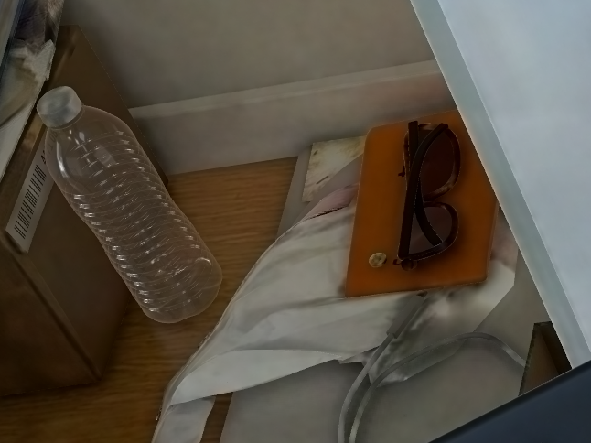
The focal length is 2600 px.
The z-distance from the camera to the spot at (392, 354) is 1.65 m.
From where the picture was taken, the spot at (103, 280) is about 1.79 m away.
In the real scene, the clear plastic water bottle @ (155, 251) and the glasses @ (438, 161) are separated by 0.20 m, point to point.
From the viewpoint of this photo, the glasses @ (438, 161) is 1.75 m away.
